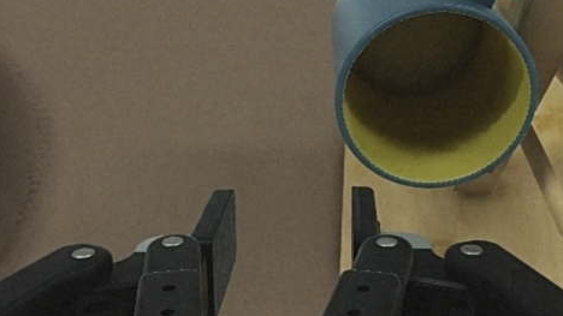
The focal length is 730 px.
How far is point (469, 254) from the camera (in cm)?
15.6
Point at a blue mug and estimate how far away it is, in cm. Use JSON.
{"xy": [449, 99], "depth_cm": 36.2}
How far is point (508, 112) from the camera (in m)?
0.31
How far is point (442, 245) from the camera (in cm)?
44.8
